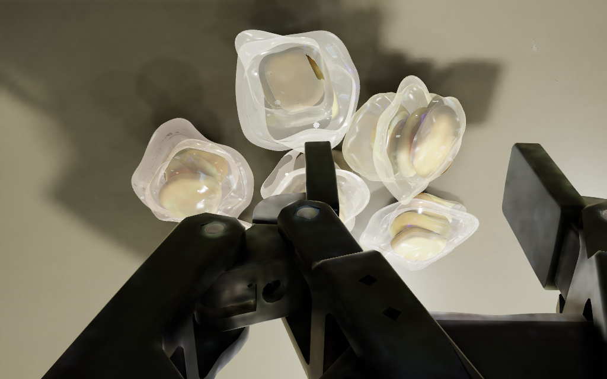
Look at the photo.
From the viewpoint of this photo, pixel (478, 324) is 9.9cm away.
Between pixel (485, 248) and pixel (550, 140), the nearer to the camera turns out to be pixel (550, 140).
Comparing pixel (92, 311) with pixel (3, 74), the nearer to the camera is pixel (3, 74).
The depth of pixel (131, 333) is 9.4cm.
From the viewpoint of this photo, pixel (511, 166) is 16.6cm away.
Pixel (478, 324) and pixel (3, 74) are 21.4cm apart.
